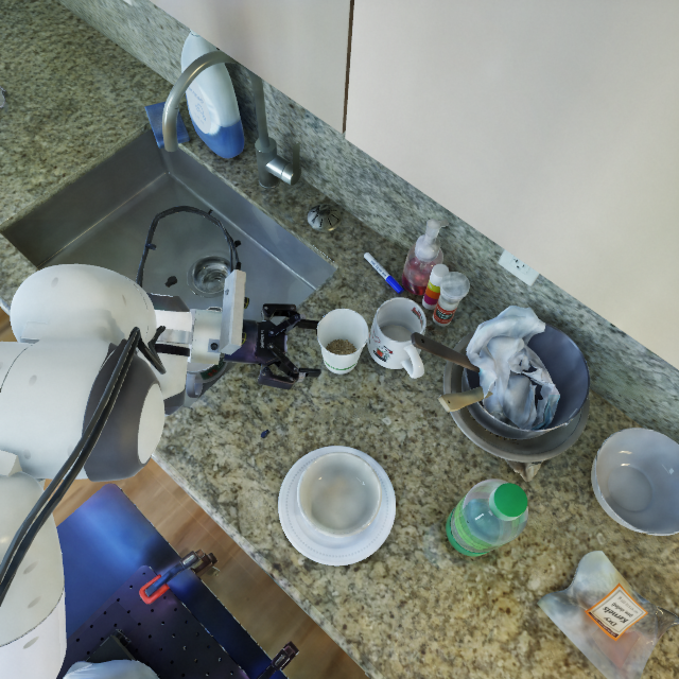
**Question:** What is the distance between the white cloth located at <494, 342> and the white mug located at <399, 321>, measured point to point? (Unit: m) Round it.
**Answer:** 0.20

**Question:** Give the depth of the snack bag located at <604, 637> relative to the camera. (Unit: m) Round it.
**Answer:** 0.88

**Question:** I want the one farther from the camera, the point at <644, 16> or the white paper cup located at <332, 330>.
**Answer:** white paper cup located at <332, 330>

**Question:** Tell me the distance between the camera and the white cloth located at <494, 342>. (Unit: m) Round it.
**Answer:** 0.97

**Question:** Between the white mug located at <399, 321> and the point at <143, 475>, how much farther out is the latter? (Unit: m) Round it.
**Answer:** 0.75

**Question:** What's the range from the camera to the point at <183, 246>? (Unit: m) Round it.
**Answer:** 1.39

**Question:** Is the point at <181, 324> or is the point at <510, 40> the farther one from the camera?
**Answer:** point at <181, 324>

